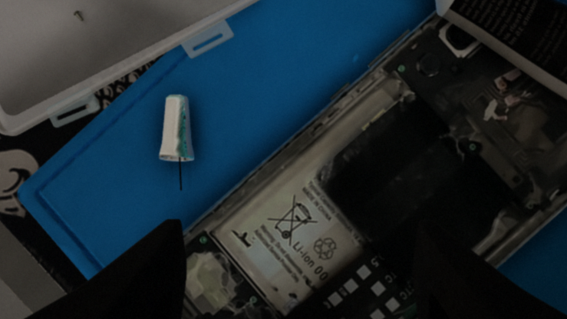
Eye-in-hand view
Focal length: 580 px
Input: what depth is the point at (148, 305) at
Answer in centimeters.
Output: 9.3 cm
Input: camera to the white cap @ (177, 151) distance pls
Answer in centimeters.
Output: 19.2 cm
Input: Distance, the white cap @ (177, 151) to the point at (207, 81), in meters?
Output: 0.030 m
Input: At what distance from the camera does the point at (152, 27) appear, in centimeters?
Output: 20.2 cm
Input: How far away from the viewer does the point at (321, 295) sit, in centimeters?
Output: 19.1 cm
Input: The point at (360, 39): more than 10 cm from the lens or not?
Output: yes
